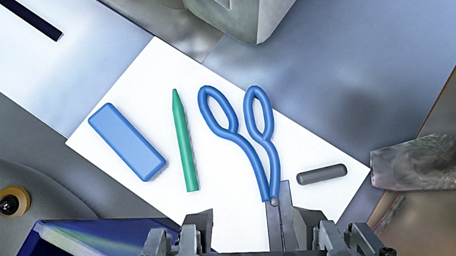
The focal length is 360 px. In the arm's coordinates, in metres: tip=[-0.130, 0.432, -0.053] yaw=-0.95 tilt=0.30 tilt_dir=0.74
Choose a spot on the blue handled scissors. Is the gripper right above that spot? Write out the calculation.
Blue handled scissors: at (277, 197)
Where the gripper would land: (250, 212)
Gap right in the image ≈ 0.019 m
Gap up in the image ≈ 0.010 m
Image right, in the arm's axes = (cos(yaw), sin(yaw)) = (cos(-0.95), sin(-0.95)) = (0.582, -0.813)
Image up, in the arm's axes = (-sin(yaw), cos(yaw)) = (0.813, 0.582)
Move = gap right · image right + gap up · image up = 0.019 · (0.582, -0.813) + 0.010 · (0.813, 0.582) = (0.019, -0.010) m
New position = tip + move = (-0.130, 0.432) + (0.019, -0.010) = (-0.111, 0.422) m
Length of the move = √(0.019² + (-0.010)²) = 0.021 m
Lined up (within 0.02 m)? 0.021 ≥ 0.02, so no
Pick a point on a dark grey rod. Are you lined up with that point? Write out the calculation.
Dark grey rod: at (316, 175)
Where the gripper would land: (250, 212)
Gap right in the image ≈ 0.048 m
Gap up in the image ≈ 0.024 m
Image right, in the arm's axes = (cos(yaw), sin(yaw)) = (cos(-0.95), sin(-0.95)) = (0.582, -0.813)
Image up, in the arm's axes = (-sin(yaw), cos(yaw)) = (0.813, 0.582)
Move = gap right · image right + gap up · image up = 0.048 · (0.582, -0.813) + 0.024 · (0.813, 0.582) = (0.047, -0.025) m
New position = tip + move = (-0.130, 0.432) + (0.047, -0.025) = (-0.083, 0.407) m
Length of the move = √(0.047² + (-0.025)²) = 0.053 m
Lined up (within 0.02 m)? 0.053 ≥ 0.02, so no
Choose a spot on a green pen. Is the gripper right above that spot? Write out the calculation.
Green pen: at (182, 138)
Where the gripper would land: (250, 212)
Gap right in the image ≈ -0.049 m
Gap up in the image ≈ 0.055 m
Image right, in the arm's axes = (cos(yaw), sin(yaw)) = (cos(-0.95), sin(-0.95)) = (0.582, -0.813)
Image up, in the arm's axes = (-sin(yaw), cos(yaw)) = (0.813, 0.582)
Move = gap right · image right + gap up · image up = -0.049 · (0.582, -0.813) + 0.055 · (0.813, 0.582) = (0.016, 0.072) m
New position = tip + move = (-0.130, 0.432) + (0.016, 0.072) = (-0.114, 0.504) m
Length of the move = √(0.016² + 0.072²) = 0.074 m
Lined up (within 0.02 m)? 0.074 ≥ 0.02, so no
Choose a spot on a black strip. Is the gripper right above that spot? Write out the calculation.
Black strip: at (23, 13)
Where the gripper would land: (250, 212)
Gap right in the image ≈ -0.191 m
Gap up in the image ≈ 0.172 m
Image right, in the arm's axes = (cos(yaw), sin(yaw)) = (cos(-0.95), sin(-0.95)) = (0.582, -0.813)
Image up, in the arm's axes = (-sin(yaw), cos(yaw)) = (0.813, 0.582)
Move = gap right · image right + gap up · image up = -0.191 · (0.582, -0.813) + 0.172 · (0.813, 0.582) = (0.029, 0.255) m
New position = tip + move = (-0.130, 0.432) + (0.029, 0.255) = (-0.101, 0.687) m
Length of the move = √(0.029² + 0.255²) = 0.257 m
Lined up (within 0.02 m)? 0.257 ≥ 0.02, so no
